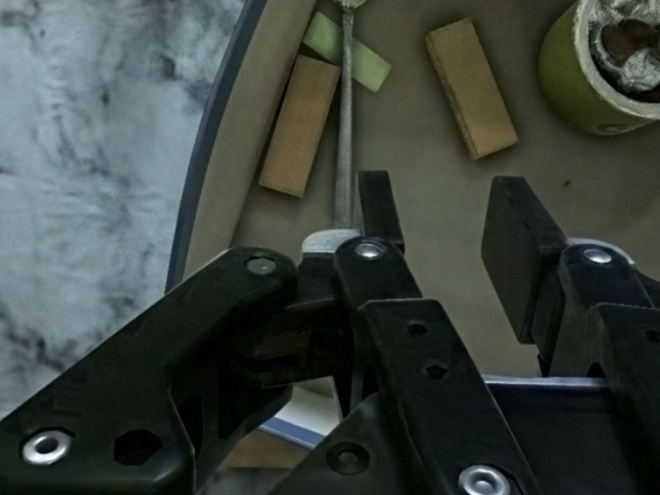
Not the pixel distance, the real one: how far is the almond seen at column 618, row 51 from the wooden block seen at column 284, row 150? Round it. Reply in plain English.
=> Roughly 18 cm.
What's the camera depth reading for the round container seen at column 637, row 89? Round it. Reply in plain English.
=> Depth: 40 cm.
What's the distance to the almond seen at column 618, row 51 from the camera position? Round it. Reply in plain English.
=> I'd estimate 39 cm.
The point at column 211, row 401 to the round container seen at column 637, row 89, how far? Round it. Reply in plain English.
=> My estimate is 36 cm.
